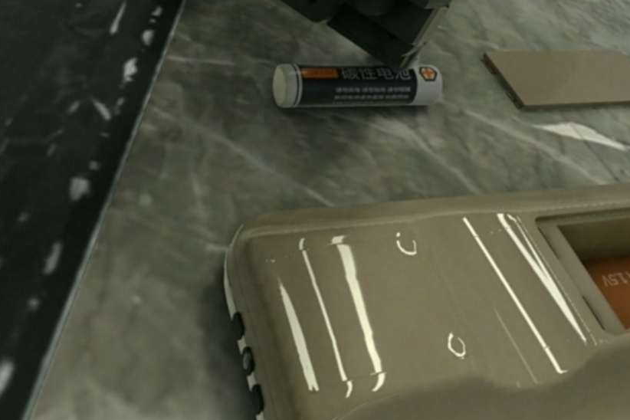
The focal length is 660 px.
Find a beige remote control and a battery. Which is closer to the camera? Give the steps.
Beige remote control: pixel (414, 331), depth ≈ 9.7 cm
Battery: pixel (310, 85), depth ≈ 15.4 cm
Compare the depths: 9.7 < 15.4
Closer to the camera: beige remote control
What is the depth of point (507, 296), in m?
0.11
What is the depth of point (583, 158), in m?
0.17
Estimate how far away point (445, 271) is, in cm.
10.8
